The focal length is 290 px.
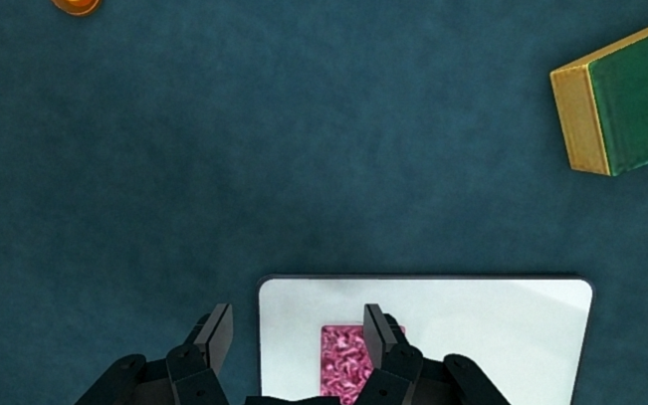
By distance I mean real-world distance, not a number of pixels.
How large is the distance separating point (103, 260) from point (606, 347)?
35.6cm

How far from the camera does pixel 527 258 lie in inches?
8.02

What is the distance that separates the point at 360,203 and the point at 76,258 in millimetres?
193

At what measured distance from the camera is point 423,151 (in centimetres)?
18.9

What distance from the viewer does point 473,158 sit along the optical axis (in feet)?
0.627

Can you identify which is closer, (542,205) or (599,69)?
(599,69)

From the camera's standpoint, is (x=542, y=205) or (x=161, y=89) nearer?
(x=161, y=89)

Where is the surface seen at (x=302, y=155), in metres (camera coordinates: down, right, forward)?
(-0.029, -0.014, 0.184)

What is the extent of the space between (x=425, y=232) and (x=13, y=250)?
0.274 m

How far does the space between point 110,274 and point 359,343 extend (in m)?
0.175

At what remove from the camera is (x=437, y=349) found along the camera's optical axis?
203 mm

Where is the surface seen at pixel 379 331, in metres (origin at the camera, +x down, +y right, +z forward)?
(0.058, 0.024, 0.131)

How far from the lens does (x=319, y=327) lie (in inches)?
7.69

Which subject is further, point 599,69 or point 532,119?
point 532,119

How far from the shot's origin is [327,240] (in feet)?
0.634

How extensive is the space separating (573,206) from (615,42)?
0.097 metres

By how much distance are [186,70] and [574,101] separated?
0.223 metres

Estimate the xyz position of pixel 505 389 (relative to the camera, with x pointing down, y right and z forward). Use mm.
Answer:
(133, 127, 211)

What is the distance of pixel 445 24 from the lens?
0.585 feet

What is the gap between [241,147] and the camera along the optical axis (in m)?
0.181

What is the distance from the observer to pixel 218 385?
0.289 feet
